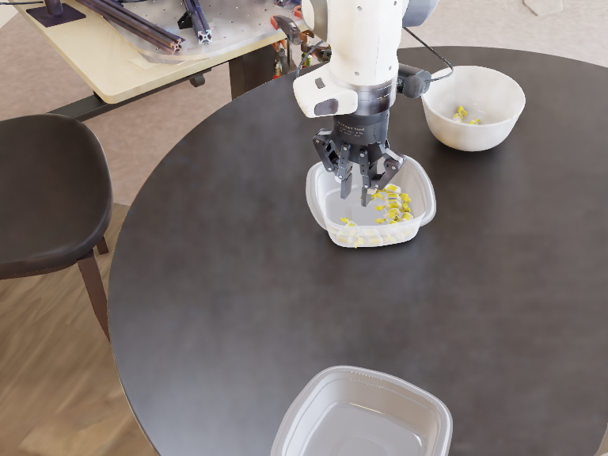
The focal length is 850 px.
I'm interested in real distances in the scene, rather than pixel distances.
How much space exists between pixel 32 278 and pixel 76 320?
0.660 feet

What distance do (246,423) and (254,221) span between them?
1.125 feet

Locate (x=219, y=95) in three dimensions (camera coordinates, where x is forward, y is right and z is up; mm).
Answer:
(2766, -274, 431)

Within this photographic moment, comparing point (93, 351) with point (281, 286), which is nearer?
point (281, 286)

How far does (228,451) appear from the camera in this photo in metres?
0.966

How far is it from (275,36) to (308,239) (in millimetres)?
578

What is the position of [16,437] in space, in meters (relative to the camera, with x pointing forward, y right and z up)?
(1.848, -0.624, -0.454)

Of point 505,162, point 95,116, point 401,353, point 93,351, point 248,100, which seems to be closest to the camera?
point 401,353

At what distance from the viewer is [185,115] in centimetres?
269.2

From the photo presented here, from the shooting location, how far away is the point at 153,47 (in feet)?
5.184

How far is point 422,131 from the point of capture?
1.386m

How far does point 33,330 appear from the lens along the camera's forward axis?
206.5cm

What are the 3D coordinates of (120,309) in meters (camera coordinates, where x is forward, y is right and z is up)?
(1.123, -0.242, -0.107)

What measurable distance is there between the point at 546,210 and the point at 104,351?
1.171 m

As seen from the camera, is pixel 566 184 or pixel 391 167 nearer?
pixel 391 167

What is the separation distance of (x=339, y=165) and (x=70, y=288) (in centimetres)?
118.9

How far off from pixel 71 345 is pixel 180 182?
88.1 cm

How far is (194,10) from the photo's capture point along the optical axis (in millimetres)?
1645

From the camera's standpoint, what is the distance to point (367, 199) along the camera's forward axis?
4.021 feet

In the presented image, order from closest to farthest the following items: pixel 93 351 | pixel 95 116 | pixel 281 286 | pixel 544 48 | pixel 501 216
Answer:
1. pixel 281 286
2. pixel 501 216
3. pixel 93 351
4. pixel 95 116
5. pixel 544 48

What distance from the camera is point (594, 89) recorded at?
1.463 m

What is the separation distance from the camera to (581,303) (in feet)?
3.659
